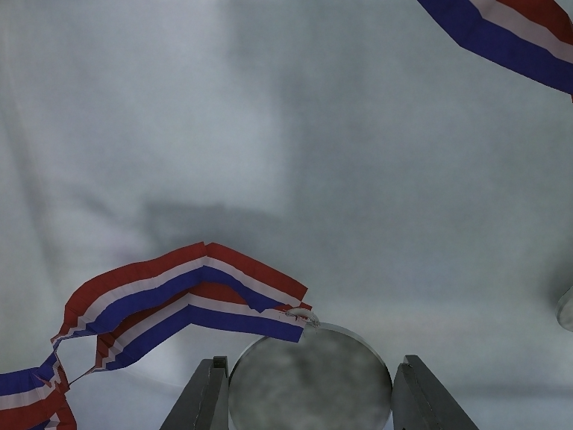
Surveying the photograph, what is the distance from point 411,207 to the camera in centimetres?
12.6

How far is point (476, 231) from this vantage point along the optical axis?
5.11 inches

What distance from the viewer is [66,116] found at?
4.52 inches

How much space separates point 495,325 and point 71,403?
0.400ft

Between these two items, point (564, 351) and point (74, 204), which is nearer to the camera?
point (74, 204)

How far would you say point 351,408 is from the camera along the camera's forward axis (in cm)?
10.9

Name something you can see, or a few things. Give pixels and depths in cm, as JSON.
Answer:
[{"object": "silver medal", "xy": [157, 287], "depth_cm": 10.2}]

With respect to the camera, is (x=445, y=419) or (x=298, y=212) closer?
(x=445, y=419)

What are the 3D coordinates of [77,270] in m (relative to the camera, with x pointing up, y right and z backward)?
(-0.015, -0.057, -0.136)

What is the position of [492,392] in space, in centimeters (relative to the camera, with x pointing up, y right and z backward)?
(-5.6, 6.5, -15.7)

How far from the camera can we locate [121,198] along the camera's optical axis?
12.5cm

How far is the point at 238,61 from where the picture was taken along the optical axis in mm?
109

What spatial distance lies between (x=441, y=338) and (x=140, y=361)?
0.091 metres

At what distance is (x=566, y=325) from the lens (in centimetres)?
13.7

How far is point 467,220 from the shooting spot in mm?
128

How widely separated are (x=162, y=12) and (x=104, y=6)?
0.47 inches

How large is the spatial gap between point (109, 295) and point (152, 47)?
0.053 m

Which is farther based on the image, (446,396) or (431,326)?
(431,326)
